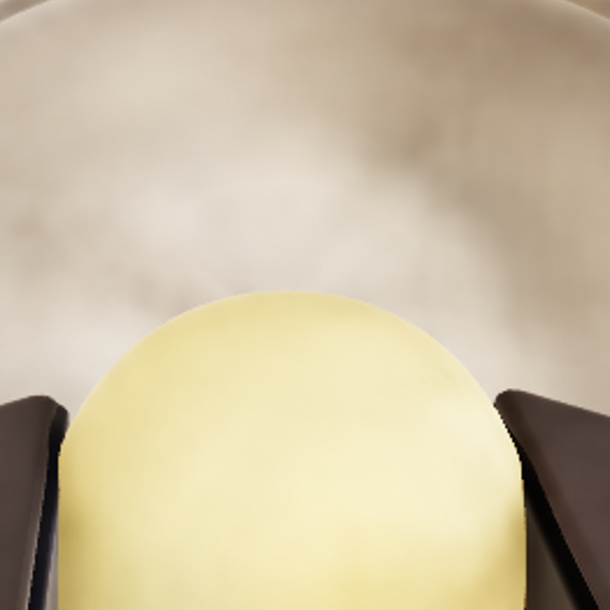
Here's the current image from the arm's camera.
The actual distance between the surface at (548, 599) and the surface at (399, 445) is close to 0.5 inches.
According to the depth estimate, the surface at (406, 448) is 2.9 inches from the camera.
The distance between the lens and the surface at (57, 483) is 3.1 inches.
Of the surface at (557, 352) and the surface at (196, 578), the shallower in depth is the surface at (196, 578).
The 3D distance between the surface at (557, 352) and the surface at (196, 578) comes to 2.2 inches.
